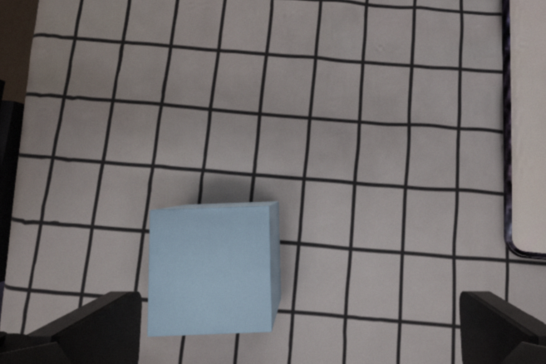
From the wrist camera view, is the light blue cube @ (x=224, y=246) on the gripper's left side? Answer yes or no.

yes

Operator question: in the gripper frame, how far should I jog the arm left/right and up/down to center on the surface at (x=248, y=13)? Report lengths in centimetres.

left by 4.8 centimeters and up by 17.5 centimeters

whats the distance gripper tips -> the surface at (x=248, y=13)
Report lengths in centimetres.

approximately 26.4 centimeters

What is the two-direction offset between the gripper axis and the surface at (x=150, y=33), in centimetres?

left by 12.6 centimeters and up by 15.8 centimeters

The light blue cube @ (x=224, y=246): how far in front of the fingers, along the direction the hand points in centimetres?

approximately 12.2 centimeters

